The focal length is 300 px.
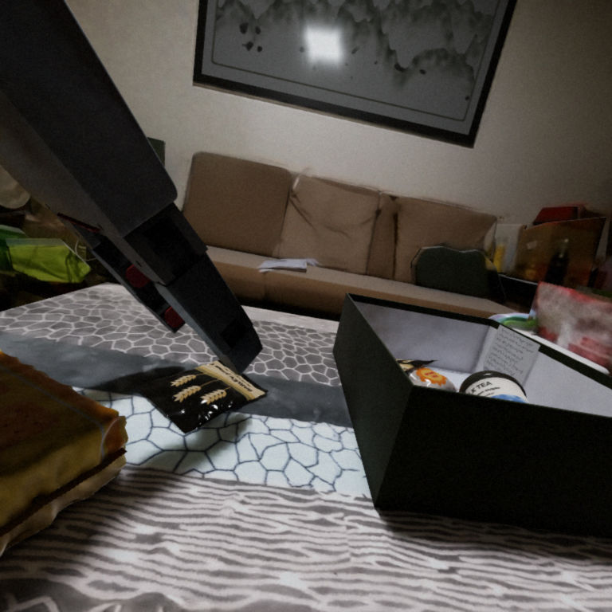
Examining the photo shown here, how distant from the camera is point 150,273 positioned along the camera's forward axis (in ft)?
0.704

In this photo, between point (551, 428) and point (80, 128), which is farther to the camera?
point (551, 428)

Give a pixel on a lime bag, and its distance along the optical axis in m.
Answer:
(48,268), 1.218 m

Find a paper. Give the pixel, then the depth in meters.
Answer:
(292, 264), 1.445 meters

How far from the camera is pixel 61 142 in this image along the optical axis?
14.2 cm

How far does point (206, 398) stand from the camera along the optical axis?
34.8cm

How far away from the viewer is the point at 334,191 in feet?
5.539

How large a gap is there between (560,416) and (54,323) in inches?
25.61

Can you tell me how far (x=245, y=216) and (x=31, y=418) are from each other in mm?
1638

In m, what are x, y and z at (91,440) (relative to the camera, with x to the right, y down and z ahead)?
(-0.149, 0.093, 0.209)

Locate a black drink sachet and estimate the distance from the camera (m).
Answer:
(214, 386), 0.370 m

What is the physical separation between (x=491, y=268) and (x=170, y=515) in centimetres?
190.1

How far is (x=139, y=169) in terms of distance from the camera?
17.1 centimetres

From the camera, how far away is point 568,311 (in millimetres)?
547

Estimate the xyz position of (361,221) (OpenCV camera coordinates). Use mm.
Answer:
(313, -475, 1703)

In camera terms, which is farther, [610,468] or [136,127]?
[610,468]

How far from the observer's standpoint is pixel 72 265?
49.95 inches

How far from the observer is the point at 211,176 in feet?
5.599

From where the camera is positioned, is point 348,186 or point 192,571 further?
point 348,186

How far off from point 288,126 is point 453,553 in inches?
83.73
